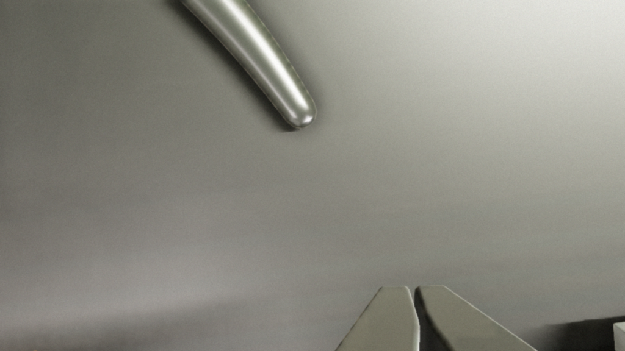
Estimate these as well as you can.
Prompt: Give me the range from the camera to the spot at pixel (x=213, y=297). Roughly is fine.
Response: around 19 cm

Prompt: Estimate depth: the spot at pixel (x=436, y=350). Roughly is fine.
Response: around 9 cm

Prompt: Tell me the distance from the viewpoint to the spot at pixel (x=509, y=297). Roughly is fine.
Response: around 19 cm

